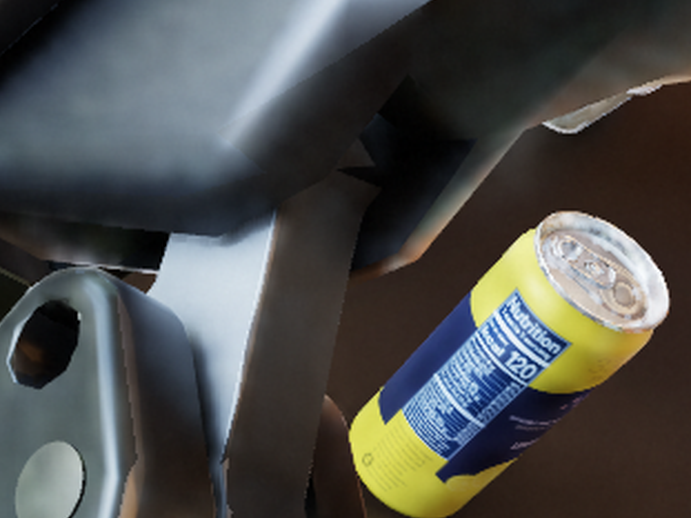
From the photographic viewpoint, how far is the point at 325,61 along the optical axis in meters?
0.084

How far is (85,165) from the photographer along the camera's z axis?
9.3cm

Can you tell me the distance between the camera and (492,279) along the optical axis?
0.521 meters

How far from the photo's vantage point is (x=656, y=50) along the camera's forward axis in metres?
0.092

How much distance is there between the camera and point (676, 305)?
0.778 m

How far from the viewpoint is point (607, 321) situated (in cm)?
49.3

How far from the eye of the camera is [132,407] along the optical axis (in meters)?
0.077

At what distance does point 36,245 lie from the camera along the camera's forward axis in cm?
11.3
